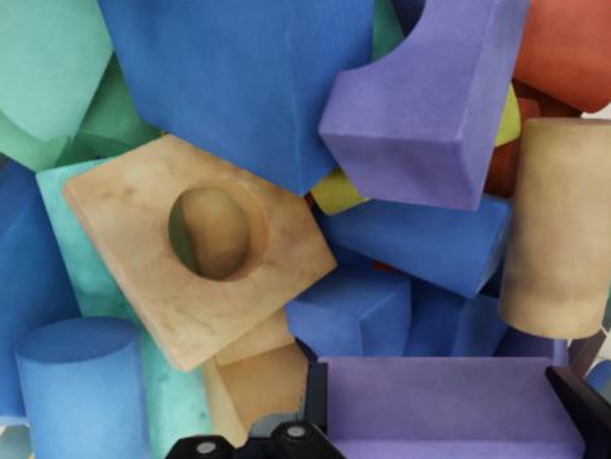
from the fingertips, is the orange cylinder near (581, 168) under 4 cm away no
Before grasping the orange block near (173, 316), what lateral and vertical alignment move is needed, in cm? 8.5 to the left; 1.6 up
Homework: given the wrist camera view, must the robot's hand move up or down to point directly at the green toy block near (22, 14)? up
